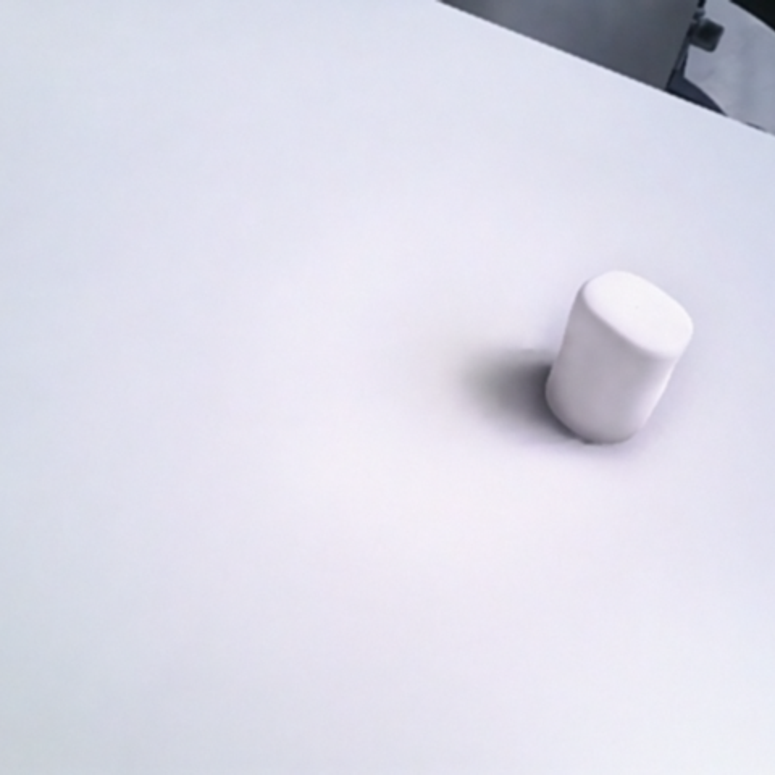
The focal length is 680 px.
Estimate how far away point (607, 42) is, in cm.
45.8
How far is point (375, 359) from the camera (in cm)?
12.2
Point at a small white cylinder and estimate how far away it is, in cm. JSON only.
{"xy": [628, 339], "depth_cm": 10.6}
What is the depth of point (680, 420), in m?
0.129
